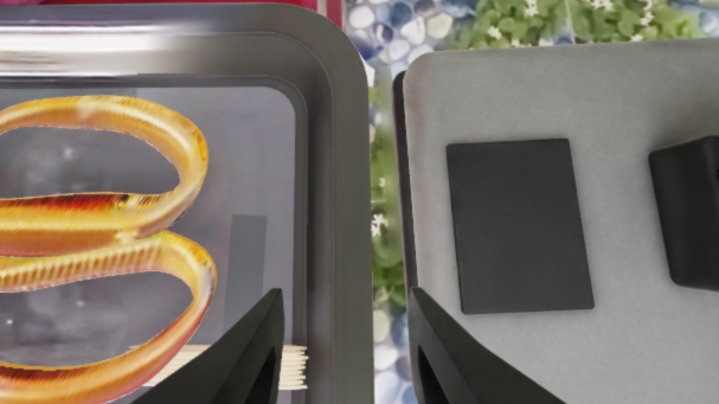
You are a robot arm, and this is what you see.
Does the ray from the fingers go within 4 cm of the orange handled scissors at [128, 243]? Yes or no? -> no
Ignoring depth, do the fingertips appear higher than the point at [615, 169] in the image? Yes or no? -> no
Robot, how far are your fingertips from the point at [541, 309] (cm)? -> 41.9 cm
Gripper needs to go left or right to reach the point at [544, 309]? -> right
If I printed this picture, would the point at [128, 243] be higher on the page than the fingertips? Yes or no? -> yes
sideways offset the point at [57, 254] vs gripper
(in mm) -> 98 mm to the left
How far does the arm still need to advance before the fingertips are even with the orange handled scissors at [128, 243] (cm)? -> 2.5 cm
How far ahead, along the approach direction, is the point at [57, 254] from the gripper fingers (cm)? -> 2.3 cm
